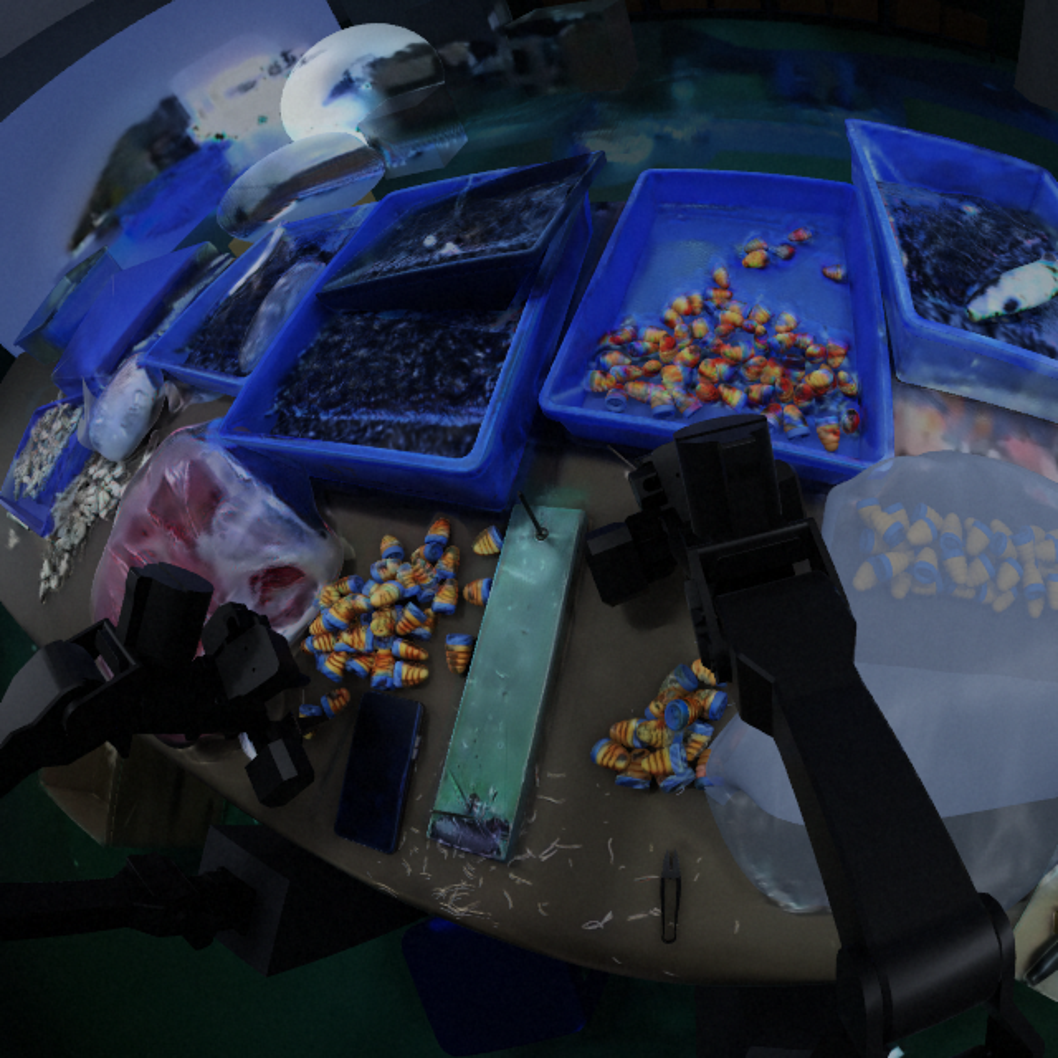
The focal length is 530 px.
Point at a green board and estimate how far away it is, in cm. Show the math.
Position in the image: (538, 534)
Edges: (469, 667), (553, 687)
Apparent size = sqrt((553 - 469)^2 + (687 - 667)^2) = 86 px
True size: about 7.9 cm
Distance from the camera = focal length * true size / apparent size = 530 * 7.9 / 86 = 48.7 cm
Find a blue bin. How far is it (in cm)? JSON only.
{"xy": [943, 369], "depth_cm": 44.1}
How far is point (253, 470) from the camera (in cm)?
55.5
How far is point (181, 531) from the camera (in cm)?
52.3
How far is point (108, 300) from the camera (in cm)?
115.4
